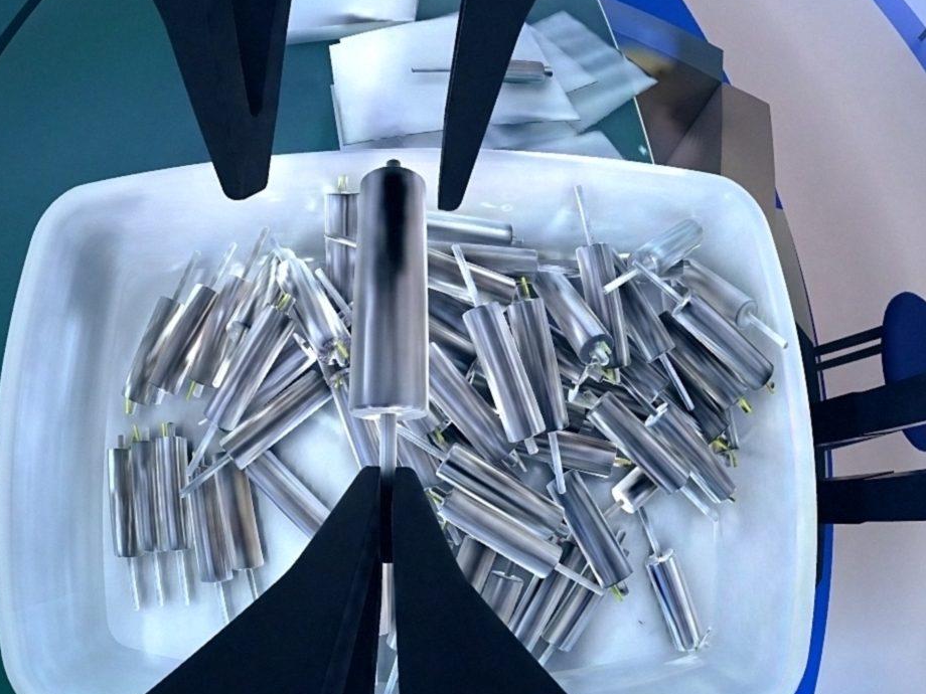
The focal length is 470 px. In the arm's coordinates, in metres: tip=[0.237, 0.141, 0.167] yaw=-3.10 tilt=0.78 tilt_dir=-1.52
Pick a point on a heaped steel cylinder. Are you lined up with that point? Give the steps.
Heaped steel cylinder: pixel (533, 553)
Going straight down, the gripper lands at: (404, 481)
Offset right in the picture ~ 0.050 m
Offset up in the picture ~ -0.028 m
Picture right, in the arm's axes = (cos(yaw), sin(yaw)) = (cos(-3.10), sin(-3.10)) = (-0.999, -0.042)
Picture up, in the arm's axes = (-sin(yaw), cos(yaw)) = (0.042, -0.999)
Move = offset right * picture right + offset up * picture up = 0.050 * (-0.999, -0.042) + (-0.028) * (0.042, -0.999) = (-0.051, 0.026) m
Target = tip + move = (0.237, 0.141) + (-0.051, 0.026) = (0.186, 0.167) m
Distance to move = sqrt((-0.051)**2 + 0.026**2) = 0.057 m
Lined up (within 0.02 m)? 0.057 >= 0.02, so no
